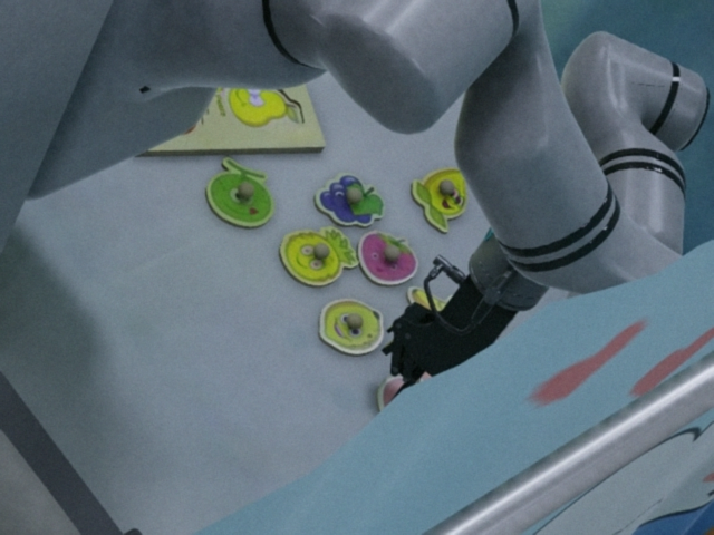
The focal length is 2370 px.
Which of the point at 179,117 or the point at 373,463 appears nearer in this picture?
the point at 373,463

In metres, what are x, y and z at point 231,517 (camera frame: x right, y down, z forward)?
(-0.039, 0.079, 0.743)

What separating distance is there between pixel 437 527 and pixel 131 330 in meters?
0.997

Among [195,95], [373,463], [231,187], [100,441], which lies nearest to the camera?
[373,463]

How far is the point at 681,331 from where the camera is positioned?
39.77 inches

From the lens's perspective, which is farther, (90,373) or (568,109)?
(90,373)

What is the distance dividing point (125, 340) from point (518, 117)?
0.493 m

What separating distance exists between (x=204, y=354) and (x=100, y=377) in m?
0.084

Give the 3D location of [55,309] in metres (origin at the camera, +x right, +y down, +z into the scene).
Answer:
(-0.213, 0.030, 1.674)

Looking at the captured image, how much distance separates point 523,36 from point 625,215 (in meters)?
0.132

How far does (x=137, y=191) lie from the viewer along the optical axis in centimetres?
176.1

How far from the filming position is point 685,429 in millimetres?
1274

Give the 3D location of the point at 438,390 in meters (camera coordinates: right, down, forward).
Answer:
(0.028, 0.043, 0.818)

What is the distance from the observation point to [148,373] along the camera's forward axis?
1672 mm

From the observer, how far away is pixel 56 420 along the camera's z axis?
1.622 meters

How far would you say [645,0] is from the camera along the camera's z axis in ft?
5.942

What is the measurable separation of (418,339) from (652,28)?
0.331 metres

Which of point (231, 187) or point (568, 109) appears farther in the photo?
point (231, 187)

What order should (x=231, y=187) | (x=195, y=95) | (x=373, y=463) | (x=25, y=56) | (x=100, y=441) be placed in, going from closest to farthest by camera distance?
(x=373, y=463), (x=25, y=56), (x=195, y=95), (x=100, y=441), (x=231, y=187)

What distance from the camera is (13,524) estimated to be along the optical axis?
95.29 inches

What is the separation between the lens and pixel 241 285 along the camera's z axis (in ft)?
5.731

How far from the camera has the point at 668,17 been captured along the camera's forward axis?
1811mm

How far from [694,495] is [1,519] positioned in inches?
38.93
